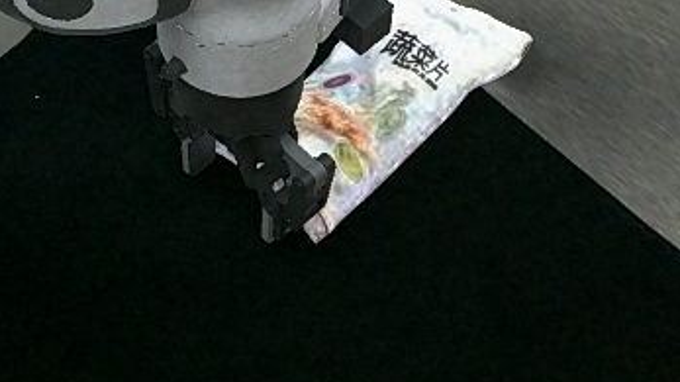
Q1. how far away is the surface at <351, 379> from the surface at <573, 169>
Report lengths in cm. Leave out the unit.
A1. 21.6

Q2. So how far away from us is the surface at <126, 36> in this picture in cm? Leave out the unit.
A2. 115.5

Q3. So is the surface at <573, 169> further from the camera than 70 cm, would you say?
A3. Yes

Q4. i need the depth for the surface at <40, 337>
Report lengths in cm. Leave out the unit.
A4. 103.2

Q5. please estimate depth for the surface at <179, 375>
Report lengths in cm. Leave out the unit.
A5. 102.4

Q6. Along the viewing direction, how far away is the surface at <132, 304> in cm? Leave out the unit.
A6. 104.8

